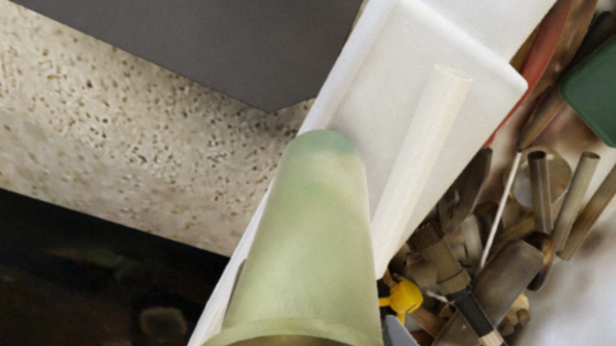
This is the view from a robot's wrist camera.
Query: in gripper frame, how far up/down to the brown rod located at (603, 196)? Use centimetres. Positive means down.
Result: 5.9
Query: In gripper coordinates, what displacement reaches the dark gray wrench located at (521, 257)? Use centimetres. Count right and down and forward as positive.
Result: 13.8, 10.4, 21.6
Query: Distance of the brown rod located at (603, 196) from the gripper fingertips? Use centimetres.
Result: 33.4
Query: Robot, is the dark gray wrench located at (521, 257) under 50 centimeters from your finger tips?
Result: Yes
